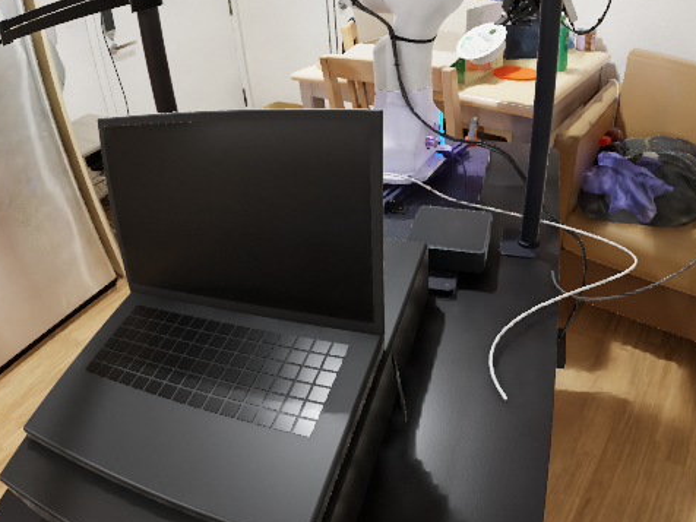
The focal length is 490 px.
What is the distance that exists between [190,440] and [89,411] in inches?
5.08

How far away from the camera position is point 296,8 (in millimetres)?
2644

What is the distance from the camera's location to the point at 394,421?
517 mm

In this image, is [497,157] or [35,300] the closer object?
[497,157]

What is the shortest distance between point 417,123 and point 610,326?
1138mm

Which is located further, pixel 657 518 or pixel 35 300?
pixel 35 300

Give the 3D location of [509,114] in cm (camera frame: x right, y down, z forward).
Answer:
(42.9, -40.1, 123.3)

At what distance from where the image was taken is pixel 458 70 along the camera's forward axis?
1.337m

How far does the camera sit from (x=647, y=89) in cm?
145.5

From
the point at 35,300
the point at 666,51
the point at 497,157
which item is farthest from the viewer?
the point at 35,300

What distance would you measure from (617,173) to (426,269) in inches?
37.34

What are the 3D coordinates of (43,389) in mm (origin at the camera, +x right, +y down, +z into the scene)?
(-1211, 483, 1625)

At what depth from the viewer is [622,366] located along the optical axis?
1376mm

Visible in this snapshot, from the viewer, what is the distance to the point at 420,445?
0.488m

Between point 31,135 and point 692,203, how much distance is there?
2.283 m

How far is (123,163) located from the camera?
1.664 ft

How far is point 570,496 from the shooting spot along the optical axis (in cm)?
107.1

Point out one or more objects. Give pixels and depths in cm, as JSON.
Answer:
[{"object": "small computer", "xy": [451, 227], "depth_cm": 72.1}, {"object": "laptop", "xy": [268, 379], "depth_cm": 45.0}]
